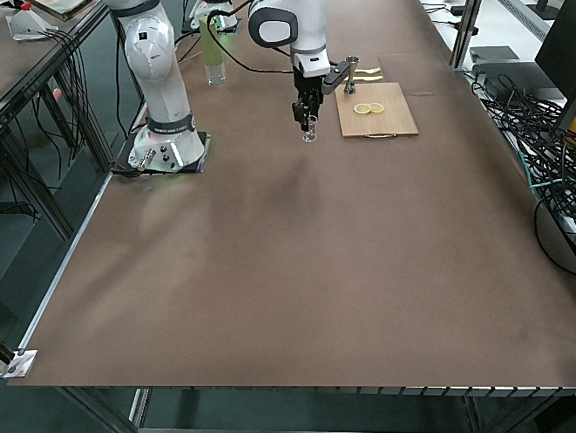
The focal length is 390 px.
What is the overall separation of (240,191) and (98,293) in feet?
1.438

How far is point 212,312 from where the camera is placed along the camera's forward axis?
0.826 m

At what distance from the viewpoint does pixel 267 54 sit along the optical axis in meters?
1.704

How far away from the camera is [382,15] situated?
1.970 meters

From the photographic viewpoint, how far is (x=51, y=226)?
1925mm

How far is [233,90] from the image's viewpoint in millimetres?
1495

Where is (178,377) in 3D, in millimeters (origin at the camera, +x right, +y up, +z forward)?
(-207, -304, 731)

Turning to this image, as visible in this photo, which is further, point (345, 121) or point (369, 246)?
point (345, 121)

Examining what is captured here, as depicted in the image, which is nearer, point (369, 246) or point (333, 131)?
point (369, 246)

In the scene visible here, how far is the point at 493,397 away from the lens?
4.547ft

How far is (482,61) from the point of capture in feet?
5.167

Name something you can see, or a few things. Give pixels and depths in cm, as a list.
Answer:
- green bottle (218,76): 149.3 cm
- wooden cutting board (396,115): 130.7 cm

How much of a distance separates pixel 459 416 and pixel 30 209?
6.597 ft

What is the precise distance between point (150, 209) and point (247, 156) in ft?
1.086

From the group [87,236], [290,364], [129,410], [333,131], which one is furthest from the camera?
[129,410]

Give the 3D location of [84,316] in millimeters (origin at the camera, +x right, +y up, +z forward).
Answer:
(-436, -214, 832)

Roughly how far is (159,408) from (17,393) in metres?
0.556

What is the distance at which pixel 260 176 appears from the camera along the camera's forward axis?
1.133m
